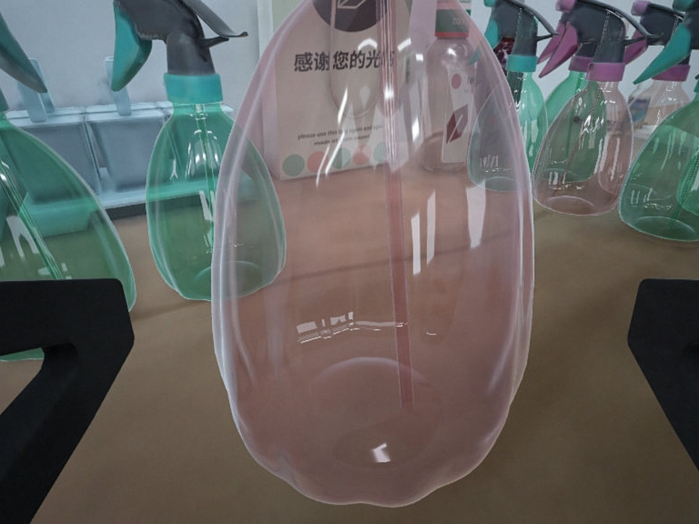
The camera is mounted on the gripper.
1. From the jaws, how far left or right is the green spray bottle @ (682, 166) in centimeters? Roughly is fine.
right by 24
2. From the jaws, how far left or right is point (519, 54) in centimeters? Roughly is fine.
right by 14
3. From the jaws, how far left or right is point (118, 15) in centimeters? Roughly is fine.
left by 15
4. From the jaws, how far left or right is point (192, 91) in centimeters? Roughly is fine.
left by 11
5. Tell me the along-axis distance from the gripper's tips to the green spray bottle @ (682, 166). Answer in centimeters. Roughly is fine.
27
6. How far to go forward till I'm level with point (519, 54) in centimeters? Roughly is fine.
40
